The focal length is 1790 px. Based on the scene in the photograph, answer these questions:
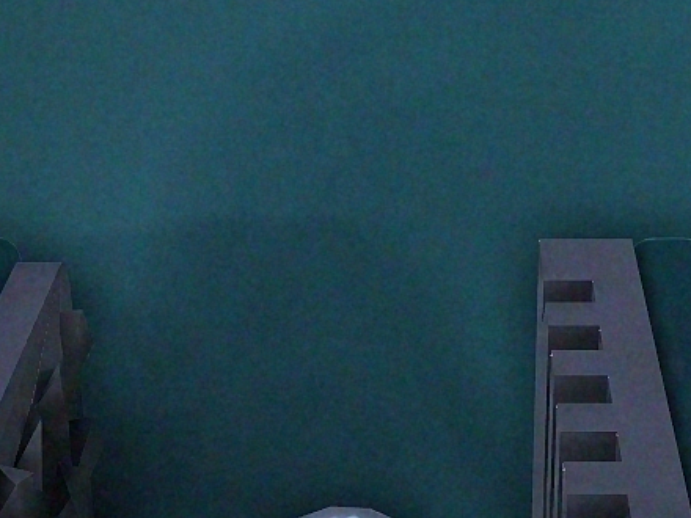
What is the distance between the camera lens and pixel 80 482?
0.08 meters

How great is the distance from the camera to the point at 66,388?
77 millimetres

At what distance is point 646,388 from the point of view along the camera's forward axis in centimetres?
6.5

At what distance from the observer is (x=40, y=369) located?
7.4cm

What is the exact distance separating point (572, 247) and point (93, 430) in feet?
0.07

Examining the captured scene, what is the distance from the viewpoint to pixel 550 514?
0.226 ft

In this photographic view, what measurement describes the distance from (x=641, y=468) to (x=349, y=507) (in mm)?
29

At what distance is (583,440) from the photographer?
0.06m

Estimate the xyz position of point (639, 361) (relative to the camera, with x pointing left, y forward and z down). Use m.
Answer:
(-0.011, 0.067, 0.004)

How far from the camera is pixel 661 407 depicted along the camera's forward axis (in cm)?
6.4

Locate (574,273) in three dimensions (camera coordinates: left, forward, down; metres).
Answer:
(-0.009, 0.074, 0.001)

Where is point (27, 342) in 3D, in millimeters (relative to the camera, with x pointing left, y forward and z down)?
(13, 72, 3)

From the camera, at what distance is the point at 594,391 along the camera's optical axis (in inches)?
2.61

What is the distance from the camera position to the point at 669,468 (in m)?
0.06
